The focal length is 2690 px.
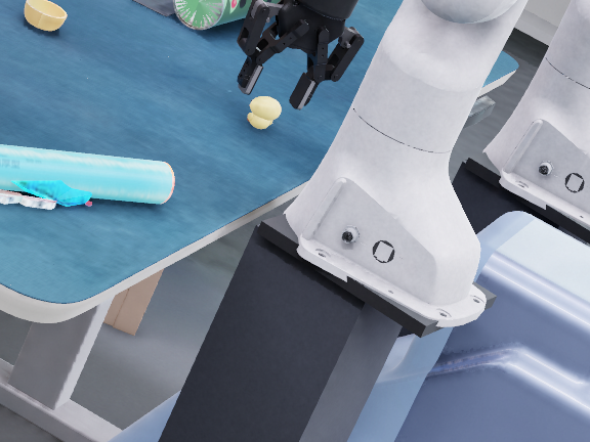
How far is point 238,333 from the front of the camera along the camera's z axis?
2.73m

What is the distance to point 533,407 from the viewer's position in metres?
2.83

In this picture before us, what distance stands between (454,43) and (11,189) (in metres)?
0.46

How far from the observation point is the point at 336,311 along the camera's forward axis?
2.68 meters

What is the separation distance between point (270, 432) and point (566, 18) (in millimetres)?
662

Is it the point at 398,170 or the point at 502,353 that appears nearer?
the point at 398,170

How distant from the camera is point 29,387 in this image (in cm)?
375.8

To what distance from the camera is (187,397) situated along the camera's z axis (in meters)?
2.77

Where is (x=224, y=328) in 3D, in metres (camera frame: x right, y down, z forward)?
(-0.071, 0.110, 2.741)

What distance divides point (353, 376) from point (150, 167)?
0.33 meters

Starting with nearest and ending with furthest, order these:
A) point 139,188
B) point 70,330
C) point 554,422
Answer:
point 139,188
point 554,422
point 70,330

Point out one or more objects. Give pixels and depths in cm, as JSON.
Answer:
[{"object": "yellow toy duck", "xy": [259, 111], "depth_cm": 293.3}, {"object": "hollow yellow hemisphere", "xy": [38, 13], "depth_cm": 293.6}]

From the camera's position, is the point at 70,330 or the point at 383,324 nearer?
the point at 383,324

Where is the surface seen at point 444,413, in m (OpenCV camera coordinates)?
(0.159, 0.206, 2.870)

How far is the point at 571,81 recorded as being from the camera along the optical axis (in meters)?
3.08

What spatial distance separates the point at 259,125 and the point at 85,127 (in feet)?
0.86

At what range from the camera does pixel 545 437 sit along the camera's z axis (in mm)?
2834

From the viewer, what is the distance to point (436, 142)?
264.9 cm
